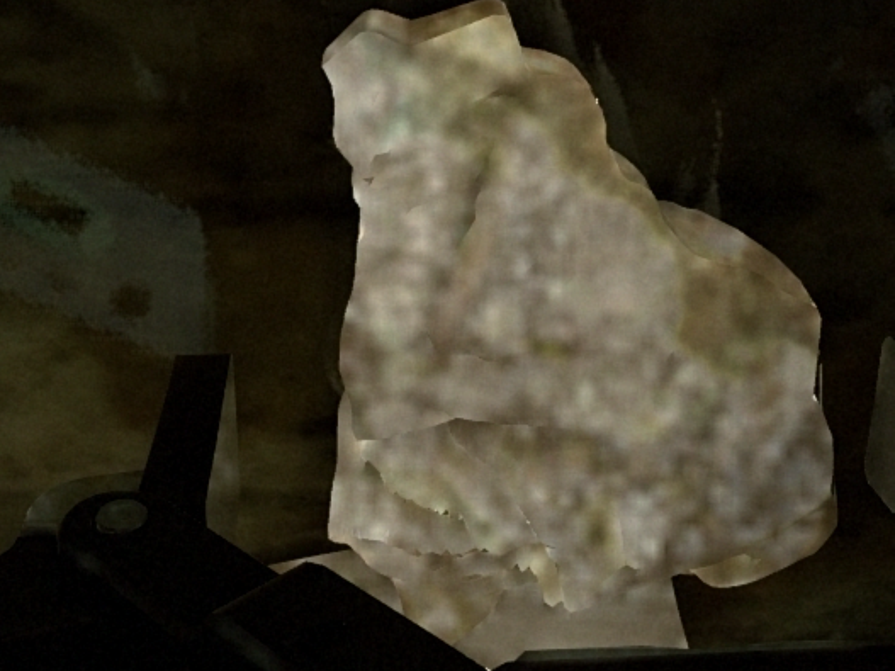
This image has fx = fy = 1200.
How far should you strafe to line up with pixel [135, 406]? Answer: left: 5.9 cm
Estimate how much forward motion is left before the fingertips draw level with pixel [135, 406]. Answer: 1.4 cm
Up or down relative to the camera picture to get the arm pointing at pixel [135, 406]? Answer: down
